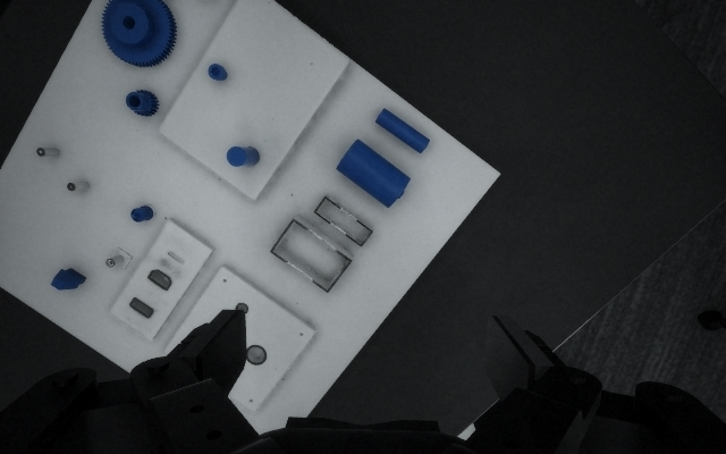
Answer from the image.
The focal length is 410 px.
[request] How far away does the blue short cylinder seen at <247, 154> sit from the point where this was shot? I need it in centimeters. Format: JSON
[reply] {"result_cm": 33.2}
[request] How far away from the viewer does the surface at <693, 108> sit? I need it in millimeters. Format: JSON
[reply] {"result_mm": 358}
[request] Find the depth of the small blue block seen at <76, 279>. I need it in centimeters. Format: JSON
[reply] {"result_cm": 39.2}
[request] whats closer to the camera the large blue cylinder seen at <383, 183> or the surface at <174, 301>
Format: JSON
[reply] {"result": "large blue cylinder seen at <383, 183>"}
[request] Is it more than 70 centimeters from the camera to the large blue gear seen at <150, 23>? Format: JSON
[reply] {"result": false}
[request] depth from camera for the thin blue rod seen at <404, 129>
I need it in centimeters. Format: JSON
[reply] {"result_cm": 35.2}
